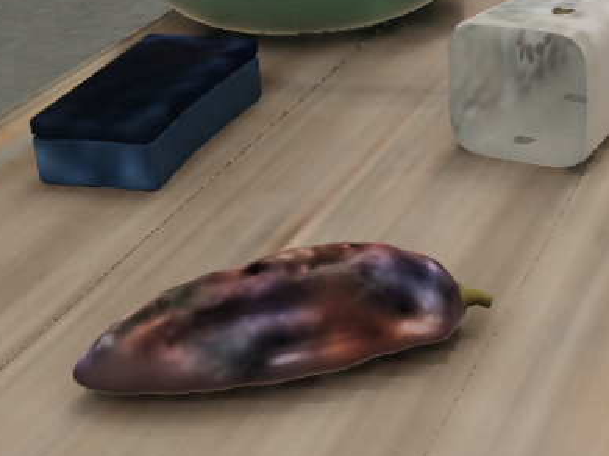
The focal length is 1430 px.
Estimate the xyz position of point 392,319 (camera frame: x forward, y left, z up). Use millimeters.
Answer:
(449, -28, -29)

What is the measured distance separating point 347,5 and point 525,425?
0.378 meters

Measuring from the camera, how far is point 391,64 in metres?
0.743

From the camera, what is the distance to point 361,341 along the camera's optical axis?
445 mm

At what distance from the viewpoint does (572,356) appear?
1.496 ft

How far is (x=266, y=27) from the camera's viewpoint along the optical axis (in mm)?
772

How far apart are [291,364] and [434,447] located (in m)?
0.054

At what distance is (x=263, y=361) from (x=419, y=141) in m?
0.227

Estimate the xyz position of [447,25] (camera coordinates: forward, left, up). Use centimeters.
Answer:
(79.8, -7.9, 11.2)

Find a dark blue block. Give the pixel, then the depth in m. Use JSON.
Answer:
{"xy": [163, 102], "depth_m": 0.624}

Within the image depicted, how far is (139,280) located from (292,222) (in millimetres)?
71

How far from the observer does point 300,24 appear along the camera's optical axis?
766mm

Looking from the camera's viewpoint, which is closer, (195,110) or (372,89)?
(195,110)

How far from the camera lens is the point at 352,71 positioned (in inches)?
29.09

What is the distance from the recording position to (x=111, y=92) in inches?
25.25

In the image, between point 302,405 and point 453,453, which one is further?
point 302,405

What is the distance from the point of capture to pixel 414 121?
2.181ft

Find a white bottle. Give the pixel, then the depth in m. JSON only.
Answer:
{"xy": [592, 61], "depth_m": 0.573}

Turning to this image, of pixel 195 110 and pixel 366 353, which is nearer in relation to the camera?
pixel 366 353
